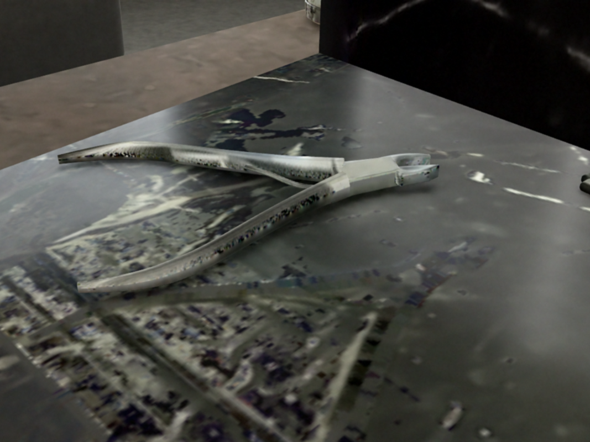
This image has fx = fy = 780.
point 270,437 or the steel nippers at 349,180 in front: point 270,437
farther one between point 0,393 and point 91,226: point 91,226
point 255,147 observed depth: 23.5 centimetres
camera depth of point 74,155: 22.0 centimetres
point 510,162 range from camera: 23.0 centimetres
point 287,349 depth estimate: 15.9 centimetres
